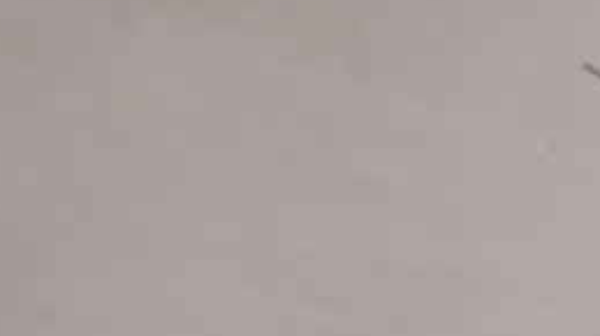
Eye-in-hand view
So how far away from us is pixel (436,77) in this picture? In metres, please. Just the number.
0.515

Depth of pixel (158,158) from the viewer? In metres, please. Just the number.
0.528

Depth to pixel (242,96), please. In metres, please. Just the number.
0.517

Can you tell if pixel (452,193) is more than 1 m away from the camera? Answer yes or no.
no

What's the distance to pixel (84,35) from the camera position? In metres, please. Just the number.
0.506

From where this photo was taken, how far away is pixel (225,163)? In metres, please. Just the number.
0.529

